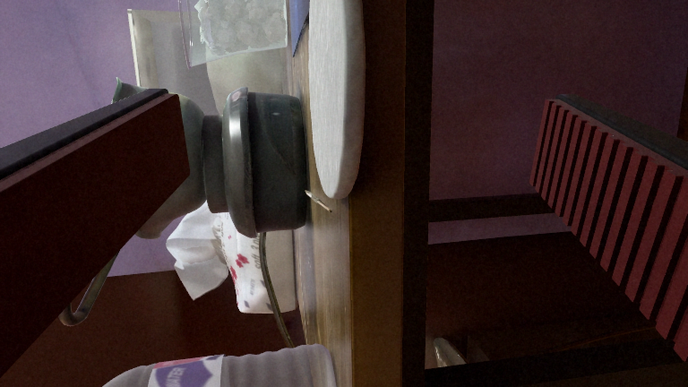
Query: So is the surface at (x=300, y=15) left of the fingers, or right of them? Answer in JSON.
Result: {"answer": "left"}
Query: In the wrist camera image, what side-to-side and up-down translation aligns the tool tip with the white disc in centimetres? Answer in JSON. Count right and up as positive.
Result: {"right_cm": -1, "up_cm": 2}
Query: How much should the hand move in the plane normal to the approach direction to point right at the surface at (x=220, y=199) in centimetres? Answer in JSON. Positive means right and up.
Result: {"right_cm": -12, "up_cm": -13}
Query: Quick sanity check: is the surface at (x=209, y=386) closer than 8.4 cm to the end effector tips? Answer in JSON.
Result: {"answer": false}
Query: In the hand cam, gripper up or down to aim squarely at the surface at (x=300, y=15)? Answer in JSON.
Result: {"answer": "up"}
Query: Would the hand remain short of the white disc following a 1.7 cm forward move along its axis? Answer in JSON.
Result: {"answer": true}
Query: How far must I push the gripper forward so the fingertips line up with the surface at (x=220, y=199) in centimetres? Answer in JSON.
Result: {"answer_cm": 21}
